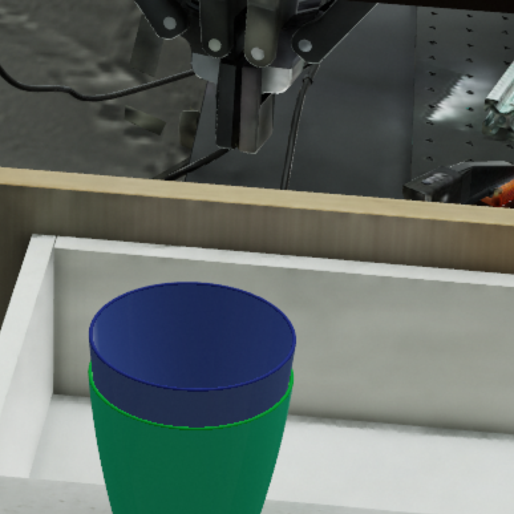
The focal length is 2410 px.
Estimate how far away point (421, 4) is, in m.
0.180
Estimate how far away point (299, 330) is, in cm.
129.7
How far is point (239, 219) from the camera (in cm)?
128.0
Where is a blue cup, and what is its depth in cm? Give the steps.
Pixel: (233, 335)
Endpoints: (90, 354), (294, 354)
Size in pixels = 294 - 90 = 204 px
Real size ≈ 7.5 cm
Depth = focal length * real size / size in pixels = 2410 * 7.5 / 204 = 88.6 cm
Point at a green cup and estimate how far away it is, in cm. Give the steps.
Pixel: (190, 488)
Endpoints: (102, 469), (272, 476)
Size in pixels = sqrt((272 - 102)^2 + (476 - 469)^2) = 170 px
Real size ≈ 6.4 cm
Depth = focal length * real size / size in pixels = 2410 * 6.4 / 170 = 90.7 cm
